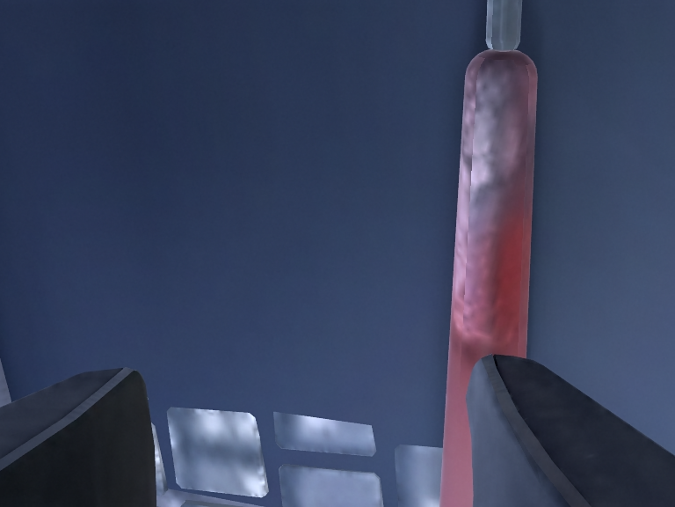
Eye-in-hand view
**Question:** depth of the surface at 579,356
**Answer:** 121 millimeters

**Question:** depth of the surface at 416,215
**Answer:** 124 millimeters

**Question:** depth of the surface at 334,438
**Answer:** 143 millimeters

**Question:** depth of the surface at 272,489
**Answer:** 152 millimeters

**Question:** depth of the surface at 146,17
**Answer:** 131 millimeters

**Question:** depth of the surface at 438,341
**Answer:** 129 millimeters

